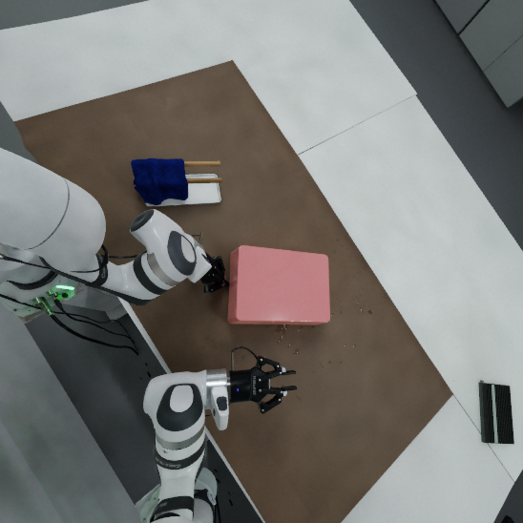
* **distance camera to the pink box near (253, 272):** 78.6 cm
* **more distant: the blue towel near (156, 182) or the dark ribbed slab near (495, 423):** the dark ribbed slab
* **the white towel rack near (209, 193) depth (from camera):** 91.7 cm
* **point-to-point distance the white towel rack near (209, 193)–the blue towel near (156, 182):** 19.0 cm
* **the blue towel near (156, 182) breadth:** 14.7 cm
